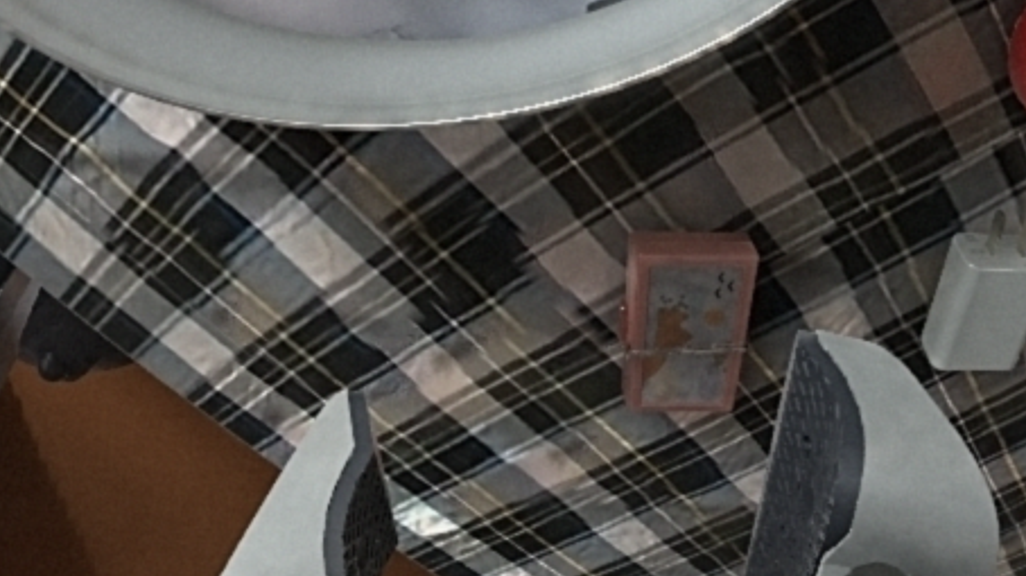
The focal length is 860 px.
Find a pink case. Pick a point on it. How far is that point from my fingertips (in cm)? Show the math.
Where the fingertips would meet: at (574, 393), depth ≈ 13.3 cm
Pink case: at (670, 272), depth ≈ 27.5 cm
Forward = object depth - fingertip depth = 27.5 - 13.3 = 14.2 cm
Right of the fingertips ≈ 3.8 cm
Down from the fingertips ≈ -3.7 cm
Straight-line distance = √(forward² + right² + down²) = √(14.2² + 3.8² + (-3.7)²) = 15.2 cm
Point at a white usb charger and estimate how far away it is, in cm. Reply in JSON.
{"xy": [995, 294], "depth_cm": 26.5}
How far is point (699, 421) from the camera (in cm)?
34.5
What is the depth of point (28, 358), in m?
0.916
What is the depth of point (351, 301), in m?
0.307
